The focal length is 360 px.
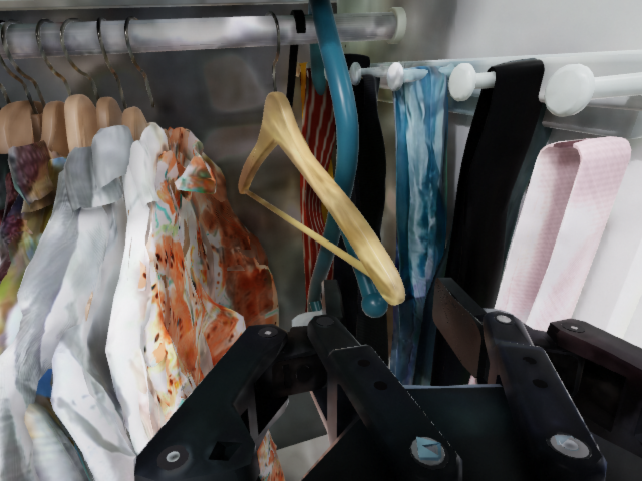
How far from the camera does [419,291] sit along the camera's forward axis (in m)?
0.353

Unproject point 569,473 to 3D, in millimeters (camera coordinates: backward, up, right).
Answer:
(-62, -39, 42)

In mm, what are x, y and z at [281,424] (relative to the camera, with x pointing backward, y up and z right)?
(-974, -506, -110)

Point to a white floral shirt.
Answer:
[121,333]

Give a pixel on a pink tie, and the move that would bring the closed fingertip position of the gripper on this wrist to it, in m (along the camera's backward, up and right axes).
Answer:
(536, 268), offset (-0.037, 0.011, 0.091)

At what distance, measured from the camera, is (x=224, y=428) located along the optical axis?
0.246 ft

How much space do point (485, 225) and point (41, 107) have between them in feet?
1.315

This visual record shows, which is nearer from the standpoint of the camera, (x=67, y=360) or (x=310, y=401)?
(x=67, y=360)

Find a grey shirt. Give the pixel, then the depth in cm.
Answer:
[50,288], 23.3 cm

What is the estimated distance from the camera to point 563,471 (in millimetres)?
62

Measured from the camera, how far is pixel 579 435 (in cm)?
6.8

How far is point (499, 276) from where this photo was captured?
28.2cm

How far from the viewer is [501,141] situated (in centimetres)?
22.6

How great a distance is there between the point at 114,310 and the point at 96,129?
0.634ft

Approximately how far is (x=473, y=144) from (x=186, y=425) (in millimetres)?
232

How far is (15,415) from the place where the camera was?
202mm

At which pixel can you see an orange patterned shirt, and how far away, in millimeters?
[166,364], 262 millimeters

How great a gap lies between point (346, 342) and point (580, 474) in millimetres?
58

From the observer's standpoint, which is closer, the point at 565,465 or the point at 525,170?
the point at 565,465

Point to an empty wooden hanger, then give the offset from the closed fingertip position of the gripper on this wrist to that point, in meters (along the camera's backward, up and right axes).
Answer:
(282,126), offset (-0.190, 0.141, -0.069)

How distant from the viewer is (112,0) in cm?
48.4

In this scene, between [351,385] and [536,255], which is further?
[536,255]
